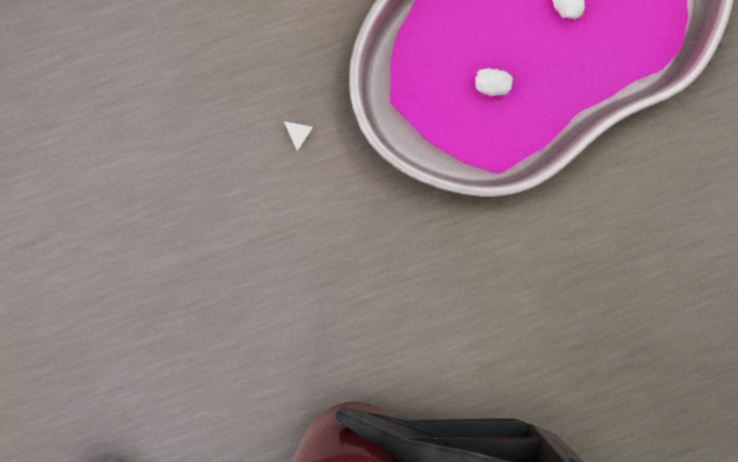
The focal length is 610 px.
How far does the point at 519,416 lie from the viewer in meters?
0.30

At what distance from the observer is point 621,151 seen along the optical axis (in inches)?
12.05

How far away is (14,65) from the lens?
307 millimetres

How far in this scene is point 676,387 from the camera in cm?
29.8

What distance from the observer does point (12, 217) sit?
0.30m

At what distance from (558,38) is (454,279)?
13.2 centimetres

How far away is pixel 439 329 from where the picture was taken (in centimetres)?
29.9

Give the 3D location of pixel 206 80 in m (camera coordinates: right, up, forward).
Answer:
(-0.082, 0.076, 0.307)

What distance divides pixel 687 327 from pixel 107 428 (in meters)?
0.29

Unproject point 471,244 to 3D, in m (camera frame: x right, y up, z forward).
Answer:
(0.051, -0.007, 0.302)

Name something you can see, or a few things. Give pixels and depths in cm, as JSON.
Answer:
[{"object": "kidney shaped tray", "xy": [388, 144], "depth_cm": 30.3}]

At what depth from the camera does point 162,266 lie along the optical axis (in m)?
0.30

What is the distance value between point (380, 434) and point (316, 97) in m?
0.17

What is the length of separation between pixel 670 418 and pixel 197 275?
0.24 meters

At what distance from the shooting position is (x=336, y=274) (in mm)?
301
